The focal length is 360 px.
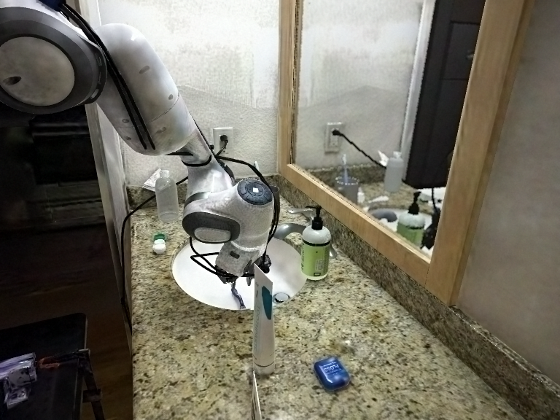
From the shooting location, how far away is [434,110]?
0.650 m

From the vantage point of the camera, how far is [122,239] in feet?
3.987

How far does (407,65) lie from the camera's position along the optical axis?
27.61 inches

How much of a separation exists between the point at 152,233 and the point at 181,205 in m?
0.228

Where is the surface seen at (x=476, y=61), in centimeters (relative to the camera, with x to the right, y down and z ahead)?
(29.6, -22.4, 54.3)

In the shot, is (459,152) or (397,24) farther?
(397,24)

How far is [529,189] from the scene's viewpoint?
20.17 inches

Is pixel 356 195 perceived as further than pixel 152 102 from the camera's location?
Yes

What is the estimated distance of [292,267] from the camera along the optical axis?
1.122 meters

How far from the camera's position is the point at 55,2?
1.298ft

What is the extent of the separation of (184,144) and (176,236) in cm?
54.9

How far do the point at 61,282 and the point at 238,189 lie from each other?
223.4cm

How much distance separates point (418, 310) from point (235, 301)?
19.88 inches

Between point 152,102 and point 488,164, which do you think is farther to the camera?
point 488,164

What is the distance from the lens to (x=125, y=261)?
1.308m

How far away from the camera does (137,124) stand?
0.498 meters

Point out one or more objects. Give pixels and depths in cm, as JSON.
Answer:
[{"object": "tall white tube", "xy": [267, 355], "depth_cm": 58.8}, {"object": "green bottle", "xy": [321, 240], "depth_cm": 82.1}, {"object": "blue floss box", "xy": [338, 378], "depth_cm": 58.5}, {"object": "translucent bottle", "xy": [165, 187], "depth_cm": 111.2}, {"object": "black power cord", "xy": [123, 302], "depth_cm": 128.5}]

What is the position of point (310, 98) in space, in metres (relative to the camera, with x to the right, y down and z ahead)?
(0.094, -0.339, 1.099)
